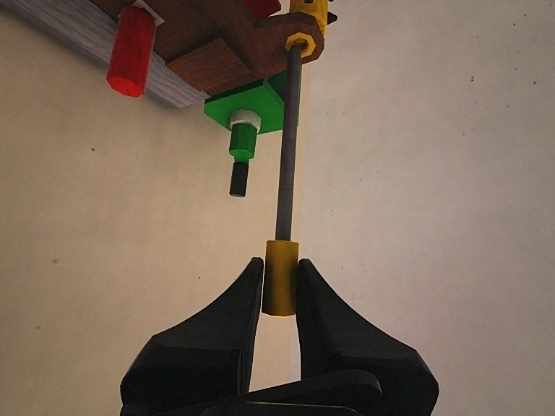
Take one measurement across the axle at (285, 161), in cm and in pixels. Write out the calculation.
True span ≈ 14.5 cm
Endpoints: (278, 316), (292, 45)
Span in the image = sqrt((292 - 278)^2 + (316 - 45)^2) = 271 px
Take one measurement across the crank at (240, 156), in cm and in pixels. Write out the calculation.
True span ≈ 6.7 cm
Endpoints: (235, 196), (245, 123)
Span in the image = sqrt((245 - 235)^2 + (196 - 123)^2) = 74 px
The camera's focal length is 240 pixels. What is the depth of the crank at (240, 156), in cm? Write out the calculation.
Distance from the camera = focal length * true span / span in the image = 240 * 6.7 / 74 = 21.7 cm
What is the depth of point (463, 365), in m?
0.30
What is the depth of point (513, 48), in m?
0.35
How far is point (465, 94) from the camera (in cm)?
37.1
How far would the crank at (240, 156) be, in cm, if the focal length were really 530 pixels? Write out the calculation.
Distance from the camera = focal length * true span / span in the image = 530 * 6.7 / 74 = 48.0 cm
